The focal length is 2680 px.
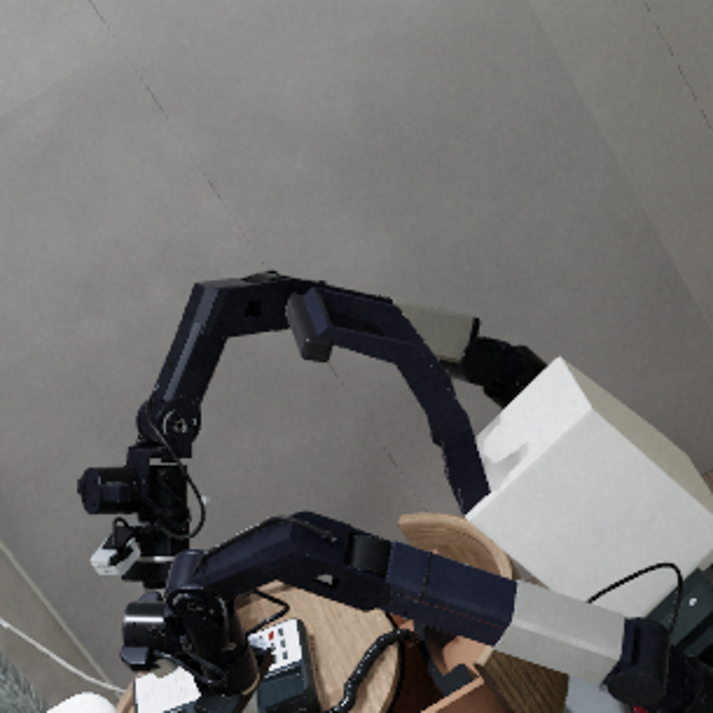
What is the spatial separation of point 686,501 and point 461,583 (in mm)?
391

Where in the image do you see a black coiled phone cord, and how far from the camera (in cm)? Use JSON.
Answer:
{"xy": [370, 660], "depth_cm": 301.9}

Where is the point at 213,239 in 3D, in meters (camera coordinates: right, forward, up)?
(-0.189, 3.541, 0.155)

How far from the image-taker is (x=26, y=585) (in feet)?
12.140

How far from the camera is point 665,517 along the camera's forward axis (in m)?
3.008

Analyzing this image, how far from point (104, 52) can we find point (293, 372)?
21.67 inches

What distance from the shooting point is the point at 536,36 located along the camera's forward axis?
3514 millimetres

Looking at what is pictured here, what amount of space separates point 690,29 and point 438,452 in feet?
2.278

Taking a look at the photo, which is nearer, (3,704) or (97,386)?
(3,704)

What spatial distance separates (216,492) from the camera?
146.78 inches

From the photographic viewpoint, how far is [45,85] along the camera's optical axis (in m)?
3.381

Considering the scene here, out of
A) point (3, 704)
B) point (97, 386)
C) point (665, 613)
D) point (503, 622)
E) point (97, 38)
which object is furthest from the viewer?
point (97, 386)

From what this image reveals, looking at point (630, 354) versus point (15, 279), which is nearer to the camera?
point (15, 279)

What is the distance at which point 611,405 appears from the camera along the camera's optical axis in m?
3.049

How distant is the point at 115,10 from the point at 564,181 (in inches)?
26.51

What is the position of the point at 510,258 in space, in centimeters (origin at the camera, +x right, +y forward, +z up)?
(21.1, 366.4, 13.4)

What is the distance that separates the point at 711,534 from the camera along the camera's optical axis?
302.2cm

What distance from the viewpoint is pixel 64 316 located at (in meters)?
3.542
